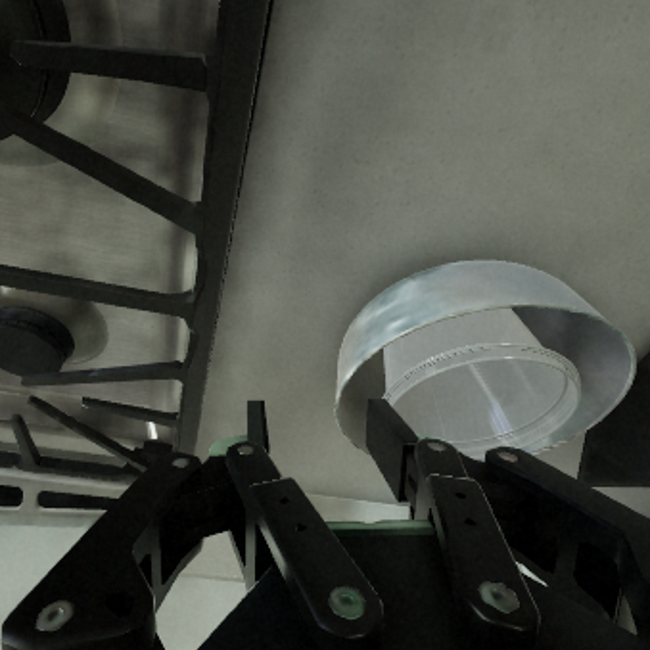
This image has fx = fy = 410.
Of the surface at (x=491, y=250) and the surface at (x=468, y=148), which one is farther from the camera? -> The surface at (x=491, y=250), by depth.
Of the surface at (x=386, y=516) and the surface at (x=271, y=384), which one is farther from the camera? -> The surface at (x=386, y=516), by depth.
Of the surface at (x=342, y=478) and the surface at (x=599, y=37), which one is farther from the camera? -> The surface at (x=342, y=478), by depth.
